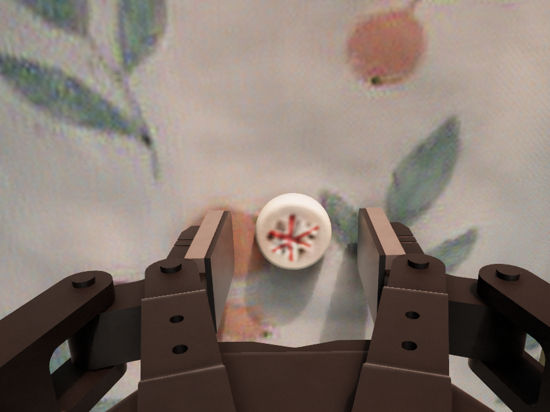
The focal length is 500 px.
The camera's distance to pixel (x=292, y=136) comes out to 15.5 cm.
In this image, the depth of pixel (x=96, y=143) is roughly 15.9 cm.
Relative to the camera, pixel (x=248, y=386) sits at a depth of 7.9 cm.
Measured in 3D, the distance from pixel (x=329, y=234) to pixel (x=292, y=136) is 3.3 cm.
The range from the camera to pixel (x=377, y=170) is 15.7 cm.
In this photo, of pixel (x=376, y=64) and pixel (x=132, y=227), the more distant one is pixel (x=132, y=227).
